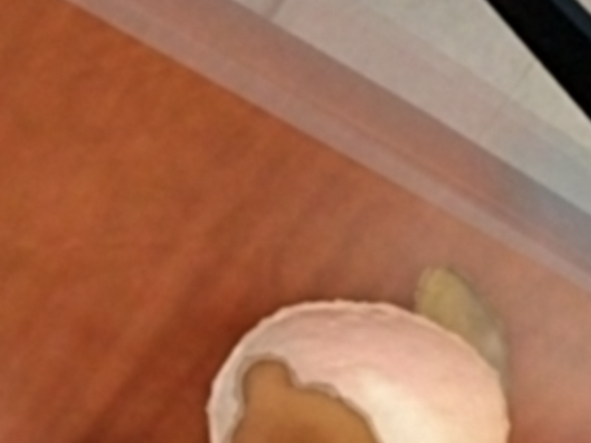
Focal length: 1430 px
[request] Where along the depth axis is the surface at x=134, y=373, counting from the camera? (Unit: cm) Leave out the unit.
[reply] 19.7
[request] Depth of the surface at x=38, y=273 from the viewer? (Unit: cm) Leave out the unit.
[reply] 18.7
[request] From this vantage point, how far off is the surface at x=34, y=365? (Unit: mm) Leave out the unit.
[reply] 193
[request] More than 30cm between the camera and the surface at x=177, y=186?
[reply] no
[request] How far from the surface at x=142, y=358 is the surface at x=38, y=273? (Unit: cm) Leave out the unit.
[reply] 2.0
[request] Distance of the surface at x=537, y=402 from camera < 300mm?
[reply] yes
